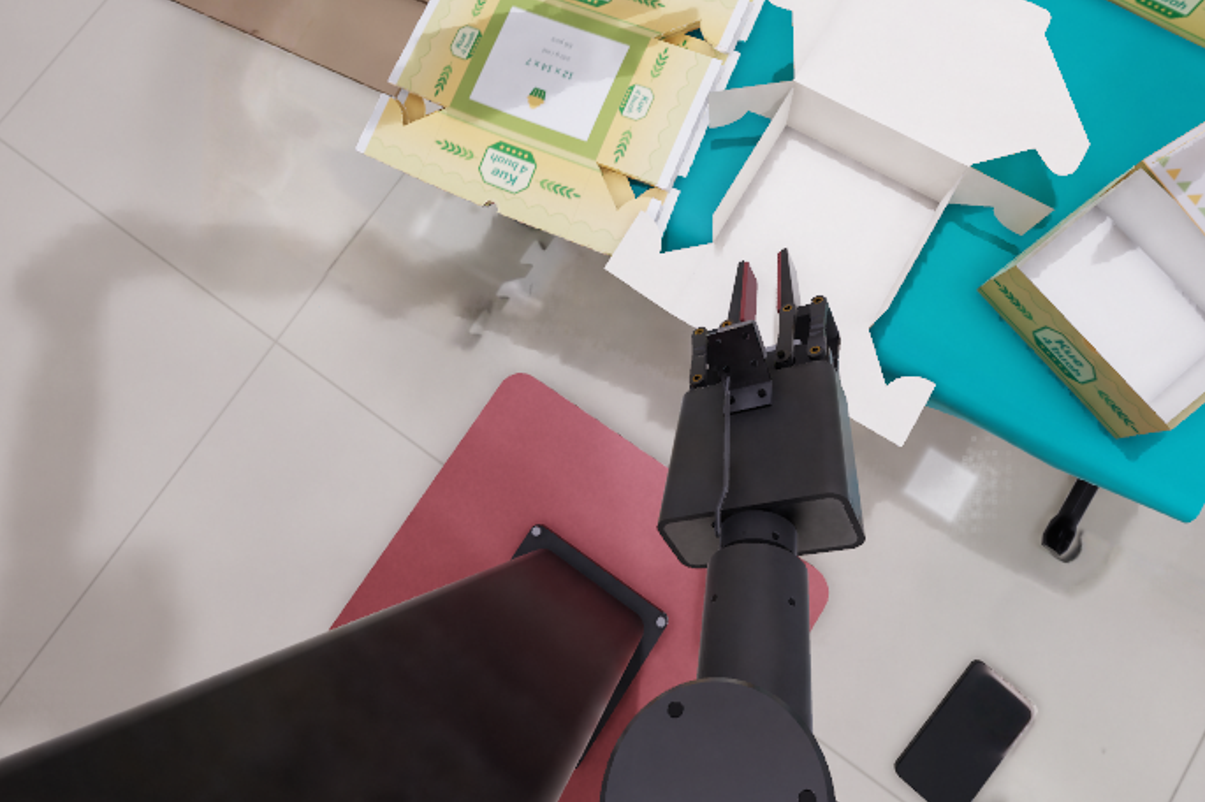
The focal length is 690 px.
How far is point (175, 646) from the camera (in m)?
0.87
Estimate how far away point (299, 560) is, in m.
0.88
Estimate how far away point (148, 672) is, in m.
0.87
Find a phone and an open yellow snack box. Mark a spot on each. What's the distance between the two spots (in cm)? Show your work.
Phone: at (936, 772), depth: about 76.9 cm
Open yellow snack box: at (1130, 319), depth: about 52.7 cm
Difference across the image: about 50.3 cm
Depth difference = 76.9 - 52.7 = 24.2 cm
Total distance = sqrt(difference across the image^2 + depth difference^2) = sqrt(50.3^2 + 24.2^2) = 55.8 cm
